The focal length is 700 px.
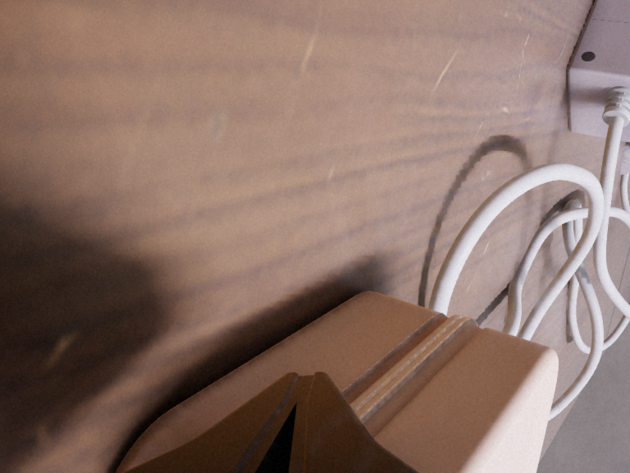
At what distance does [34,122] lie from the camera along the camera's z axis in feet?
0.274

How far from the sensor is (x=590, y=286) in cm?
35.4

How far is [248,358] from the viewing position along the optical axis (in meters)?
0.137

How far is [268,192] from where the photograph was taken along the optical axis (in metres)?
0.129

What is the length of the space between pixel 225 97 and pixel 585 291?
291 millimetres

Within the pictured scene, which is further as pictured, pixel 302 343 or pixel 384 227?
pixel 384 227

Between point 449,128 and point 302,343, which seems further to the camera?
point 449,128

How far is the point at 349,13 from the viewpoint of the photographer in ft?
0.451

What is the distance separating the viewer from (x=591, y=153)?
0.417 m

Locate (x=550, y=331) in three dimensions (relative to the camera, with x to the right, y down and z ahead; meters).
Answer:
(0.152, 0.061, 0.448)

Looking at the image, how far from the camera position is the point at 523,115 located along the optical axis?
10.43 inches

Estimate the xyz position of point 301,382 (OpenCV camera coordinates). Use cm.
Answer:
(-0.2, 1.8, 8.7)

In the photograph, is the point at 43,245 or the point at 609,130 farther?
the point at 609,130

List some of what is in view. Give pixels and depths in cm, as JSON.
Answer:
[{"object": "white power strip cord", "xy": [595, 235], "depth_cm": 28.4}]

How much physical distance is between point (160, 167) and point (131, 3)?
0.023 m

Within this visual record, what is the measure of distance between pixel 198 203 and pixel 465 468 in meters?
0.059

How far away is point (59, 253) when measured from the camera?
0.300ft

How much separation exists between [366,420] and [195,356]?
0.031m
